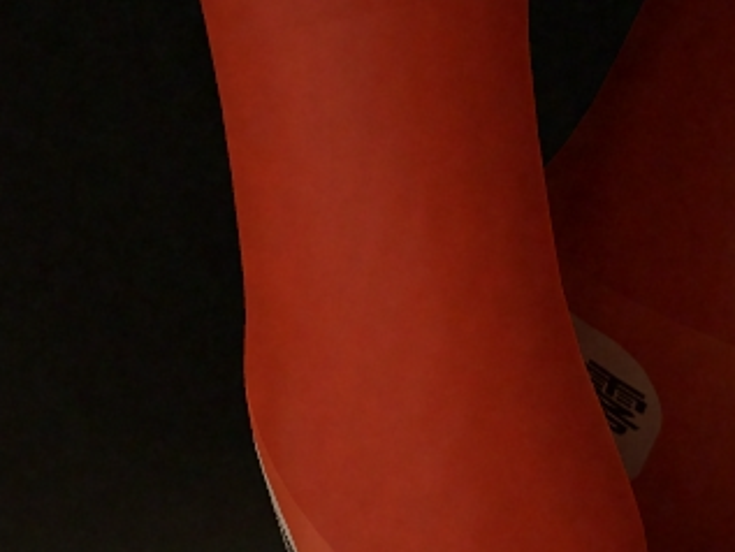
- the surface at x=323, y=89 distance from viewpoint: 36mm
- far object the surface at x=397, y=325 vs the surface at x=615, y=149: the surface at x=615, y=149
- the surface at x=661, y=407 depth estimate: 83mm
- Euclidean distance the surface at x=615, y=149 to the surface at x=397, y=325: 59mm
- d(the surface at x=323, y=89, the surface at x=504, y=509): 39mm
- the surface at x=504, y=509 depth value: 44mm
